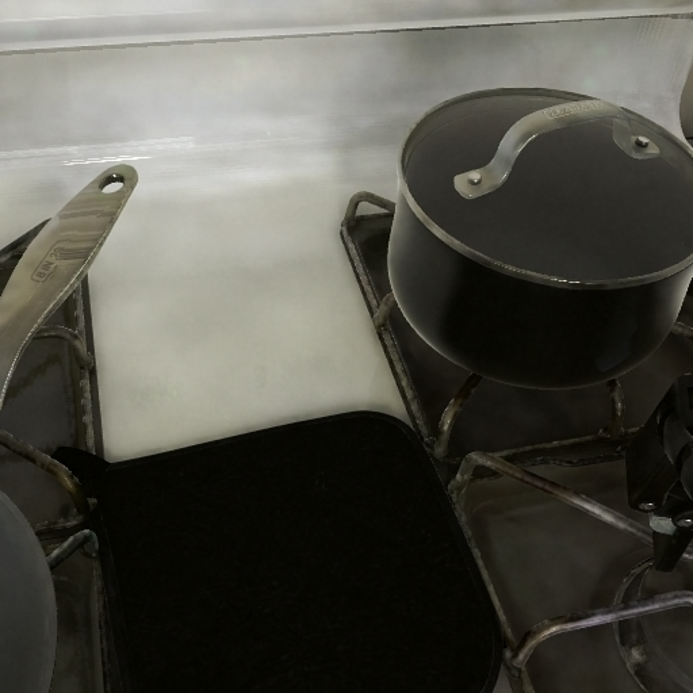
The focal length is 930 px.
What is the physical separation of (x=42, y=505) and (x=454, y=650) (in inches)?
8.98

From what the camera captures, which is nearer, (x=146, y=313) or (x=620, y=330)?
(x=620, y=330)

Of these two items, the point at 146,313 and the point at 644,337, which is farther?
the point at 146,313

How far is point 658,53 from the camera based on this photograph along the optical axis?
70.2 centimetres

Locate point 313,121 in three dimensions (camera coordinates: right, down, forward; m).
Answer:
(-0.024, -0.163, 0.674)

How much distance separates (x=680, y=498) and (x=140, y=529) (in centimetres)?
25.3

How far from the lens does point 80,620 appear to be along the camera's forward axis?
0.45m

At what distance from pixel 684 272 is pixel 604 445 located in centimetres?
11.8

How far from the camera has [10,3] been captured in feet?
1.71

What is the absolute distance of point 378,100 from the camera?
67.5 centimetres

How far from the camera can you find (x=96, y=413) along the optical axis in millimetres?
514

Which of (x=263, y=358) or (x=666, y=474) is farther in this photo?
(x=263, y=358)

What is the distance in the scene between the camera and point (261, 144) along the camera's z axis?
67.2cm

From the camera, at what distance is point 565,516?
51.4 cm

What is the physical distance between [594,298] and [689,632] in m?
0.16

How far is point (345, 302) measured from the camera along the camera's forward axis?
593 millimetres

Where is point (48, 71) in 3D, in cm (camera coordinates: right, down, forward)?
(-19.1, -17.6, 59.7)

